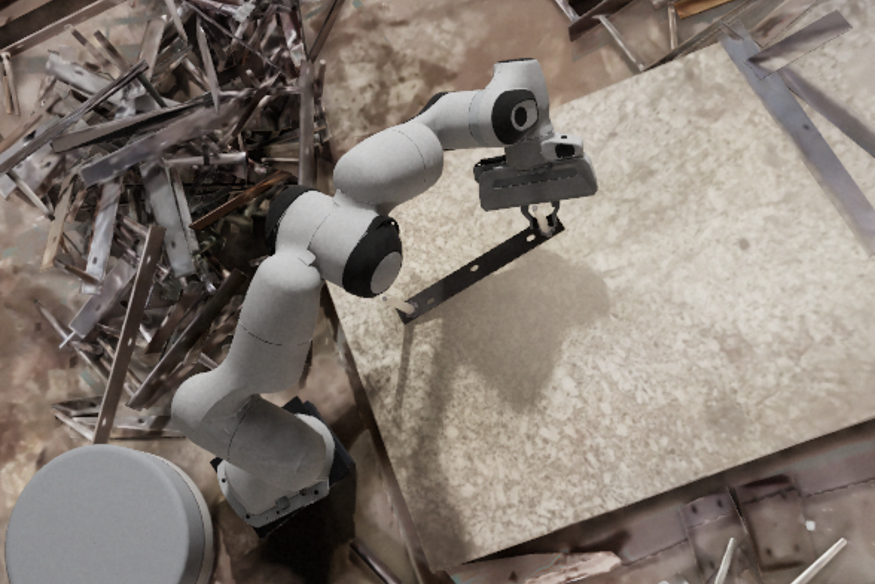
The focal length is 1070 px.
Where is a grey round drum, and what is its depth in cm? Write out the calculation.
Position in the image: (85, 578)
Opposite edges: (4, 545), (214, 545)
Apparent span = 214 − 4 = 210 px
Actual span ≈ 37.6 cm
Distance = focal length × actual span ÷ apparent span = 1070 × 37.6 ÷ 210 = 191.6 cm
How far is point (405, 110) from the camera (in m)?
2.154
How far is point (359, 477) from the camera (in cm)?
198.6
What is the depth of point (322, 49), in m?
2.223
